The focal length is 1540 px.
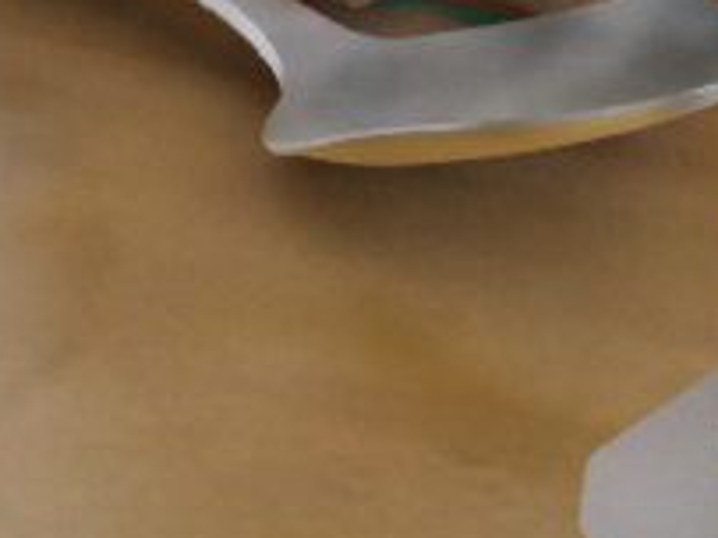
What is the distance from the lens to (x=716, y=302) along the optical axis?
0.11 m

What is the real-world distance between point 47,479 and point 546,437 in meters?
0.03

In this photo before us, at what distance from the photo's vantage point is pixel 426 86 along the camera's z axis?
141mm

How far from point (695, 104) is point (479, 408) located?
0.084ft

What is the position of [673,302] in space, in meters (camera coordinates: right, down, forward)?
(0.023, 0.003, 0.114)

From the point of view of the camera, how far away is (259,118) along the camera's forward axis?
0.466 feet

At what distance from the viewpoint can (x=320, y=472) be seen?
0.334 ft

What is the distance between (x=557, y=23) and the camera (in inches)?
5.49

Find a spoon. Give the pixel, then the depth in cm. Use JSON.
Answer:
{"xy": [323, 65], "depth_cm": 14.1}

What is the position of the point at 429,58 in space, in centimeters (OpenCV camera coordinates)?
(0.7, -1.9, 14.3)

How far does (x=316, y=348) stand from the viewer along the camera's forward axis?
113 mm

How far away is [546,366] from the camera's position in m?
0.11

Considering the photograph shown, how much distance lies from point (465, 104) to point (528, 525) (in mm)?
52

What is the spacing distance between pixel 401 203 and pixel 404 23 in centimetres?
3.4

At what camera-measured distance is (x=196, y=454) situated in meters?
0.10
